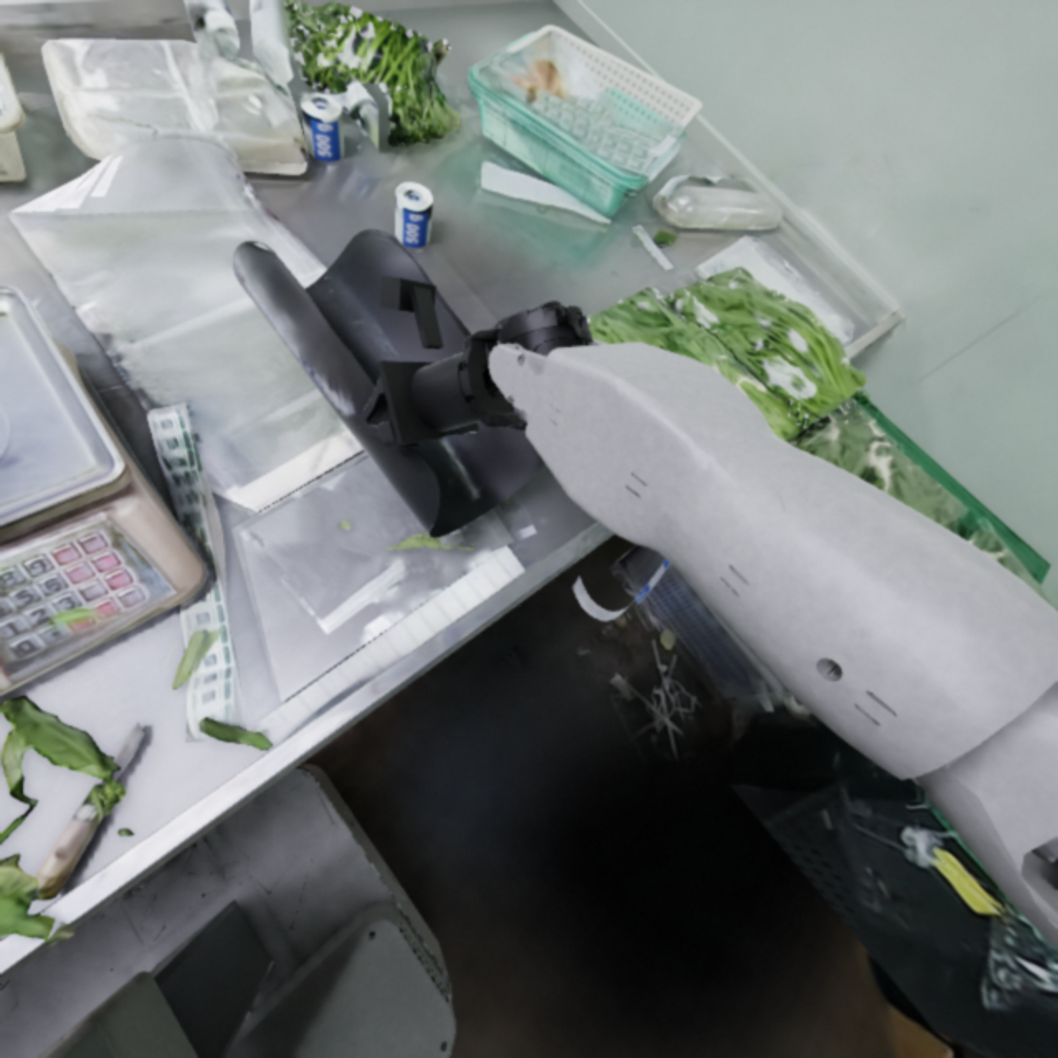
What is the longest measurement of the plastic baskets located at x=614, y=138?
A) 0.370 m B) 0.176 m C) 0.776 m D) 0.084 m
A
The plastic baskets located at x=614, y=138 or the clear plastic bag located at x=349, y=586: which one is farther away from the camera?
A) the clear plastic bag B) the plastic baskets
B
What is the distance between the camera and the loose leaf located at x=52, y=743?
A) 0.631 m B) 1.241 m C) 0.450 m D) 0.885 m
C
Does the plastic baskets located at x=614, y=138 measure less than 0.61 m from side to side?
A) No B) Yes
B
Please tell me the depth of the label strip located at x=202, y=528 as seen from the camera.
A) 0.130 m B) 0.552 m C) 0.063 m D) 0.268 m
B
